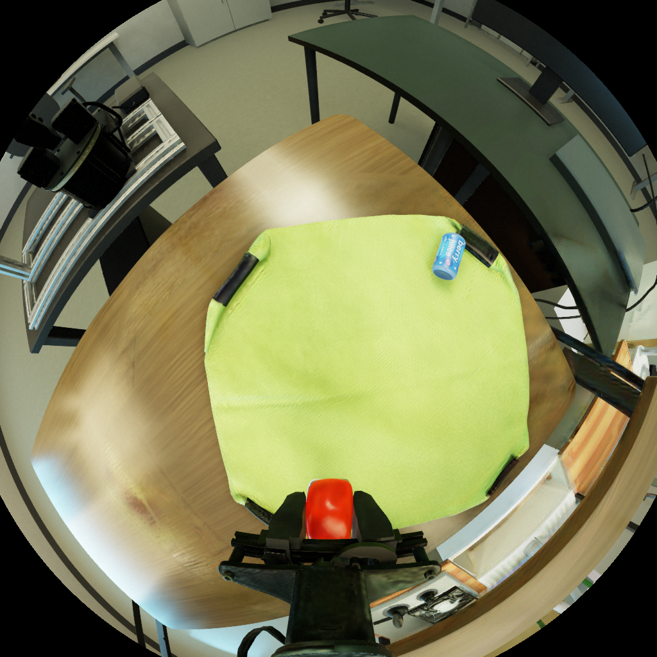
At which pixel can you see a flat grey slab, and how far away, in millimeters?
(578, 187), 279 millimeters

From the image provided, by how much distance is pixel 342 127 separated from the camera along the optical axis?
0.216 m

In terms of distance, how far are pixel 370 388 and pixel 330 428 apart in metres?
0.045

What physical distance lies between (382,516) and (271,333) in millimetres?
151

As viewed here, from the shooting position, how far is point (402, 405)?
191mm

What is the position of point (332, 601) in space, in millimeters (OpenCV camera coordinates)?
(1, 98, 53)

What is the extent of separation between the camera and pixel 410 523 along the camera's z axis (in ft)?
0.591

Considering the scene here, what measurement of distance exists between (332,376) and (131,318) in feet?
0.680

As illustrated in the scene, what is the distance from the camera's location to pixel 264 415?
192 millimetres

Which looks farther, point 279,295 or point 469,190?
point 469,190

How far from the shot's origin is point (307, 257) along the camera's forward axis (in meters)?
0.202

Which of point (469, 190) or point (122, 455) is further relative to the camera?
point (469, 190)

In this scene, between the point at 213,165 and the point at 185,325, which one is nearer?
the point at 185,325

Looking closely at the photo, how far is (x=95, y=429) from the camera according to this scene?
0.636 ft

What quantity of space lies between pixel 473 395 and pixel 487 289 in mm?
96

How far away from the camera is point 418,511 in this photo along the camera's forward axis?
0.182 meters

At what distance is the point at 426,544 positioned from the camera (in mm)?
87

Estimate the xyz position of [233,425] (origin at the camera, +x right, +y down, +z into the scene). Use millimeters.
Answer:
(-80, 81, 192)
